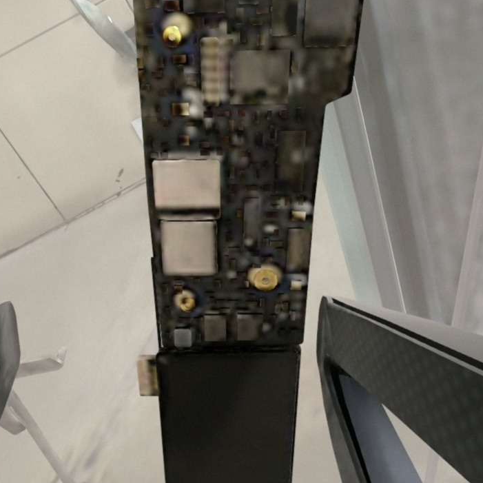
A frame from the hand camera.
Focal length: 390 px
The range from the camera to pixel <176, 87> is three inches.
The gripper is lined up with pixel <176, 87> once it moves zero inches to the right and two inches up.
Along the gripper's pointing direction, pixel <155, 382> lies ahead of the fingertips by one inch.
